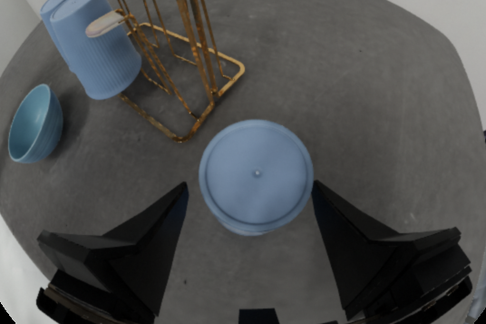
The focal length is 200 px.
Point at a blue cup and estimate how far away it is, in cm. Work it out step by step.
Position in the image: (253, 176)
Edge pixels: (205, 201), (307, 150)
Apparent size = sqrt((307 - 205)^2 + (201 - 150)^2) = 114 px
Actual size ≈ 5.6 cm
Distance from the camera = focal length * actual size / apparent size = 200 * 5.6 / 114 = 9.8 cm
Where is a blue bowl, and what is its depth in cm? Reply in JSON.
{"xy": [40, 139], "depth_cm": 16.1}
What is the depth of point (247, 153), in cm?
9.9
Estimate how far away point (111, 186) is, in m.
0.196
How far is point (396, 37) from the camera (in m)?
0.293
